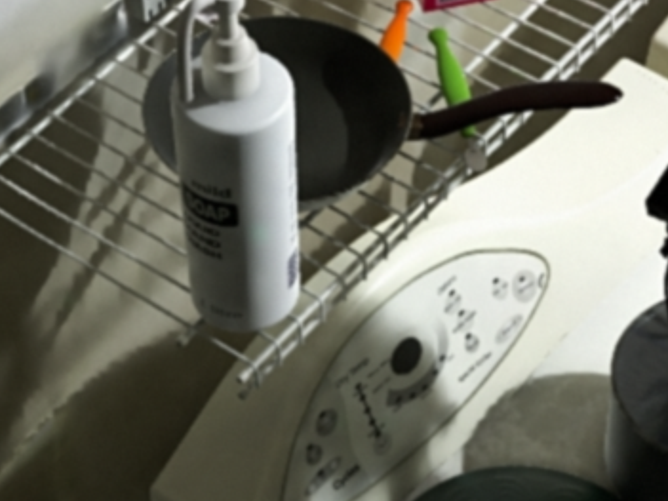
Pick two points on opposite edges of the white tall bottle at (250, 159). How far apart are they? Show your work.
True size ≈ 7.7 cm
Opposite edges: (177, 161), (294, 158)
Apparent size = √((294 - 177)² + (161 - 158)²) = 117 px
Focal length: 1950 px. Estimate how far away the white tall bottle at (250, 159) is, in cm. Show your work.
Distance from the camera = focal length × true size / apparent size = 1950 × 7.7 / 117 = 128.3 cm
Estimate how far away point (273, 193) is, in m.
1.291
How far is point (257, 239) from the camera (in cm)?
131.7
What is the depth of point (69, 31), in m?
1.572
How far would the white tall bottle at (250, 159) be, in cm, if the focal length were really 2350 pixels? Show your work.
Distance from the camera = focal length × true size / apparent size = 2350 × 7.7 / 117 = 154.7 cm
